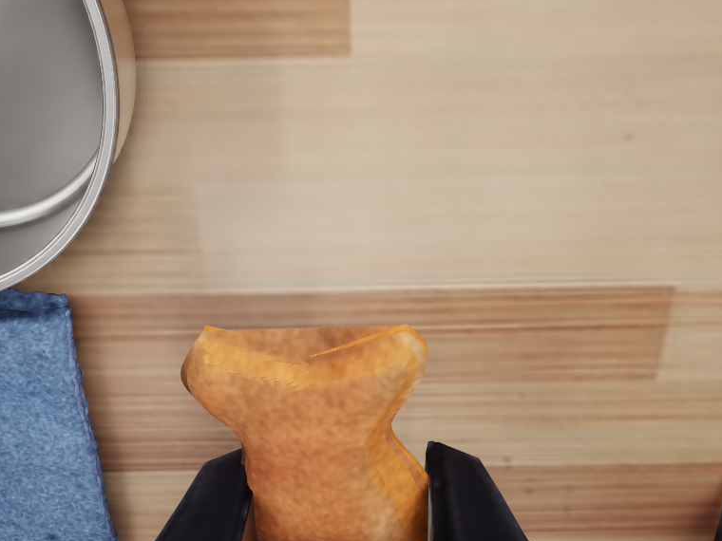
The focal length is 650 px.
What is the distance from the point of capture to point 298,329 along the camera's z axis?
11.0cm

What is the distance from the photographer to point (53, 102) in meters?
0.152

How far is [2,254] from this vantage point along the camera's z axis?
0.148 meters

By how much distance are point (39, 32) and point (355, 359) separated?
10.5cm

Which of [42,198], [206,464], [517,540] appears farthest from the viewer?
[42,198]

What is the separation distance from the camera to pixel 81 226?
0.430 feet

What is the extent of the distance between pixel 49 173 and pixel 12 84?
22mm

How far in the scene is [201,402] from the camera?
0.389ft

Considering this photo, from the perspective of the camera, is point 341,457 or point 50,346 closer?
point 341,457

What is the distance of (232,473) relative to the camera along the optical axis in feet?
0.438

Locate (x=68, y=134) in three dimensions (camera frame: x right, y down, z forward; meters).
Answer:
(-0.070, -0.033, 0.155)

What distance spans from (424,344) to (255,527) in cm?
5.6

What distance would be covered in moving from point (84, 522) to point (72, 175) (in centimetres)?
11.0

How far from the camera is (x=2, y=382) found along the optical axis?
176 mm

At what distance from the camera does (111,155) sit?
12.5cm

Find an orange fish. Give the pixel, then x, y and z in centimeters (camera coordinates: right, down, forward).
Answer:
(296, 466), at (-1.2, 3.6, 12.0)

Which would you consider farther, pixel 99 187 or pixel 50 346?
pixel 50 346

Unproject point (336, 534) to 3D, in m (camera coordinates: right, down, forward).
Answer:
(-0.005, 0.051, 0.125)
